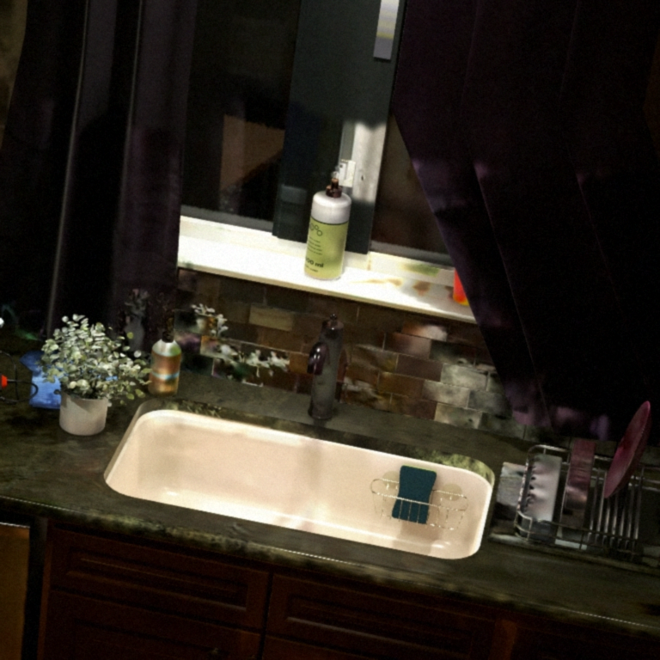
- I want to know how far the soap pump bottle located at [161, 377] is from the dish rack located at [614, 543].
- around 103 cm
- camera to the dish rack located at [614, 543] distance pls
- around 422 cm
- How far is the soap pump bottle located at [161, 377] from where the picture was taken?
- around 451 cm
